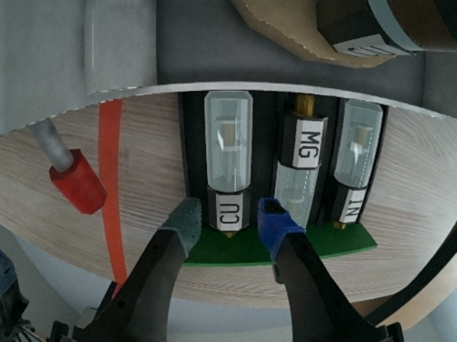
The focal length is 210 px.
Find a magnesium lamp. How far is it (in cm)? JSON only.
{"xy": [307, 154], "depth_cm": 11.3}
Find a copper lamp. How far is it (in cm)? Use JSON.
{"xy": [230, 105], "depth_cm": 10.2}
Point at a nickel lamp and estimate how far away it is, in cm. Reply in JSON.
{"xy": [367, 122], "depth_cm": 10.6}
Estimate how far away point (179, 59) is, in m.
0.081
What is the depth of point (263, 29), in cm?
6.8
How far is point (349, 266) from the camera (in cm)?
21.9
